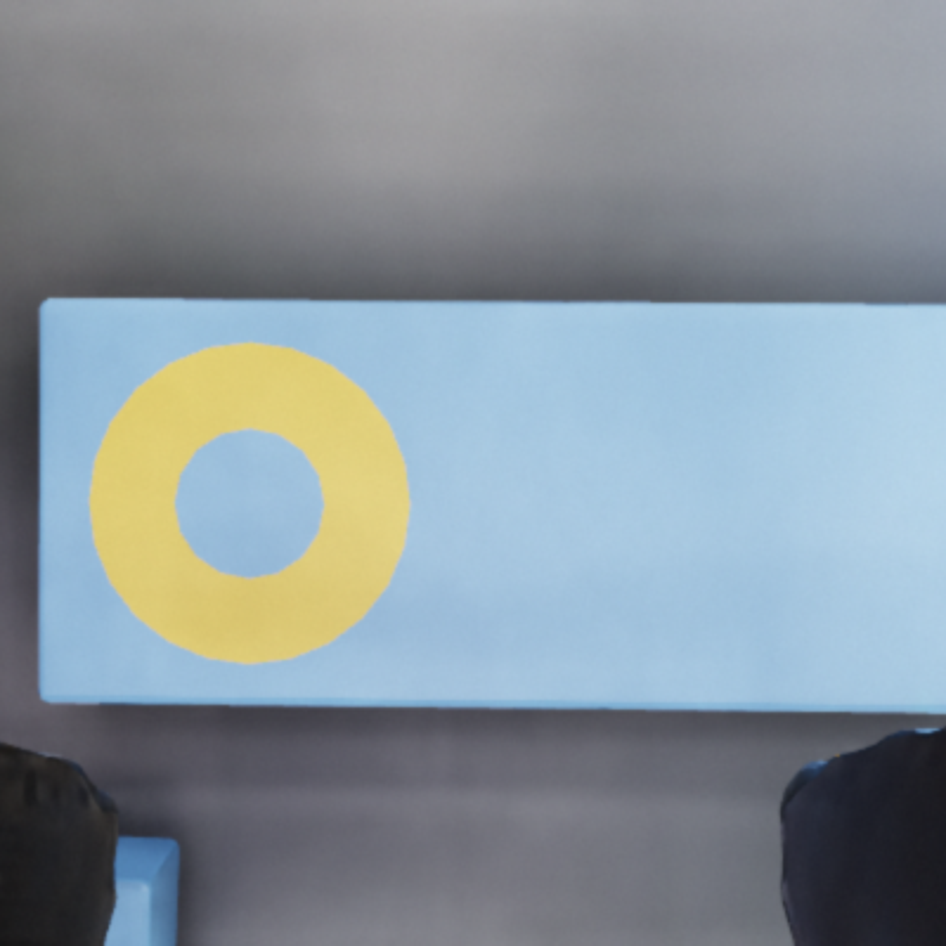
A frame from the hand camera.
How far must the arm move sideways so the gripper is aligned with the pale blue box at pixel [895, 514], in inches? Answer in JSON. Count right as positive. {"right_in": 1.8}
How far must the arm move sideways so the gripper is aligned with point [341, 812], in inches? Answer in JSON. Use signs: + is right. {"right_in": -0.4}
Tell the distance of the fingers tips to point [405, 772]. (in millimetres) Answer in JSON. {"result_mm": 34}
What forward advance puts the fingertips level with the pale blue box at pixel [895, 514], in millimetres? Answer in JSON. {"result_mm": 21}
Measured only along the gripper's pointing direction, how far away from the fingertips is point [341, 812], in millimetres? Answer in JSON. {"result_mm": 26}
